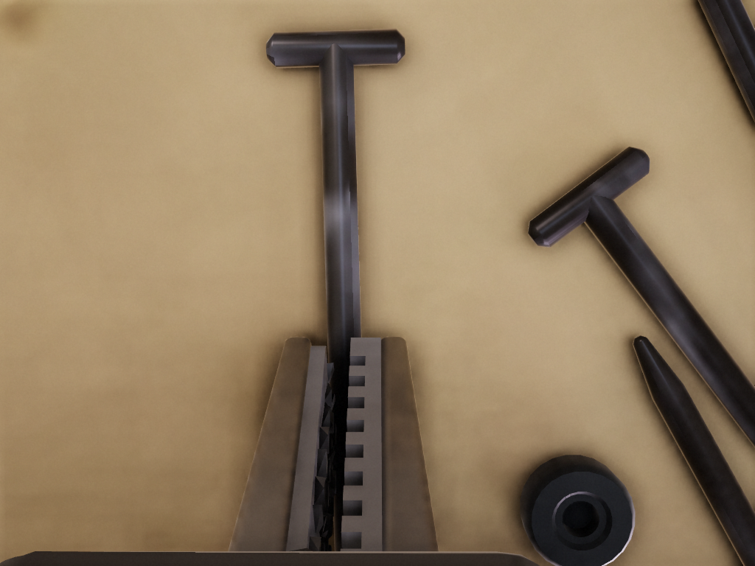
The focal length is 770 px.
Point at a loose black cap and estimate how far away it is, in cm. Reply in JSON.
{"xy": [588, 509], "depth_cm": 11.1}
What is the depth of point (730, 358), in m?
0.109
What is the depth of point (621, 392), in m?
0.113
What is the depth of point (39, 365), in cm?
11.6
